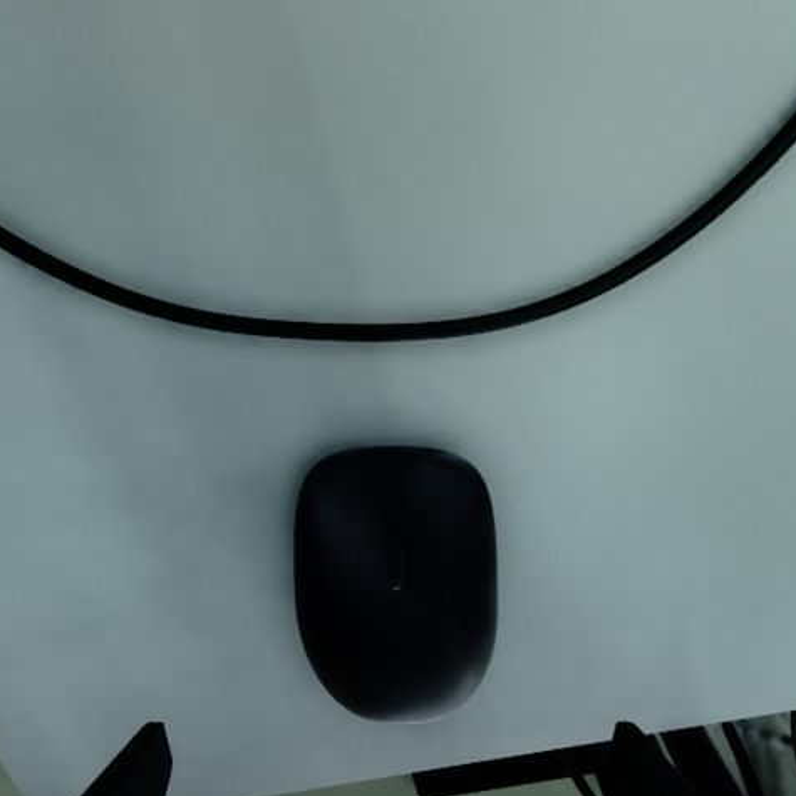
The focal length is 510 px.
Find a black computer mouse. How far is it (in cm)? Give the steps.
Position in the image: (376, 651)
Edge pixels: (295, 584), (497, 584)
Apparent span = 497 - 295 = 202 px
Physical span: about 6.6 cm
Distance = focal length * physical span / apparent span = 510 * 6.6 / 202 = 16.7 cm
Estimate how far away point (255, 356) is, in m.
0.163
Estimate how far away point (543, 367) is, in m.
0.163
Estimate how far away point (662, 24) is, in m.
0.135
